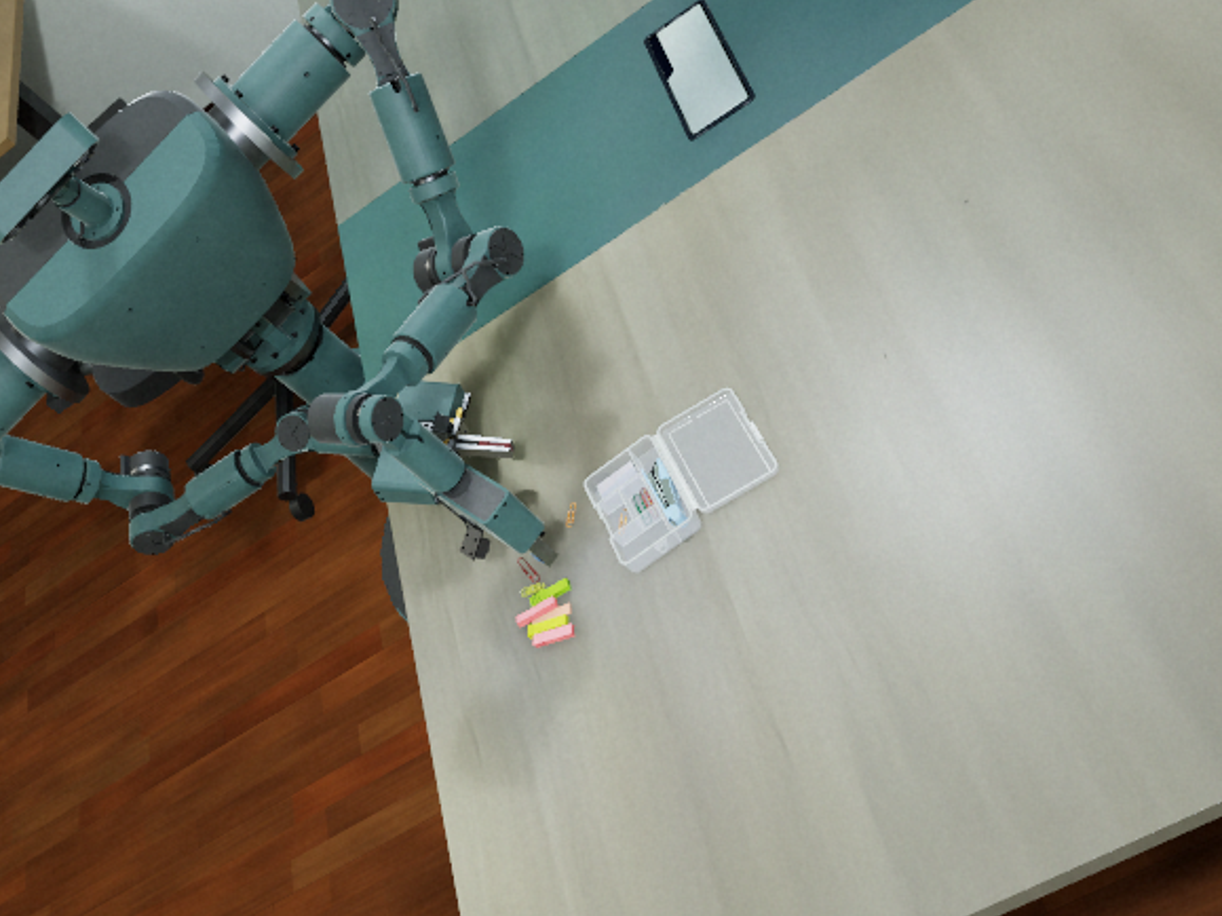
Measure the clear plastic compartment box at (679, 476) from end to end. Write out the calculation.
Physical size ≈ 20.2 cm
Edge pixels: (608, 527), (754, 424)
Apparent size = √((754 - 608)² + (527 - 424)²) = 179 px
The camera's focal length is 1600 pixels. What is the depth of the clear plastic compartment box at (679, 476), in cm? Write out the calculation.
Depth = focal length × physical size / apparent size = 1600 × 20.2 / 179 = 180.6 cm
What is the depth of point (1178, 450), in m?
1.445
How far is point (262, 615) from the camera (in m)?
3.300
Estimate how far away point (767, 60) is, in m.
2.073
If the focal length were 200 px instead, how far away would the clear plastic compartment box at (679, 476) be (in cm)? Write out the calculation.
Depth = focal length × physical size / apparent size = 200 × 20.2 / 179 = 22.6 cm
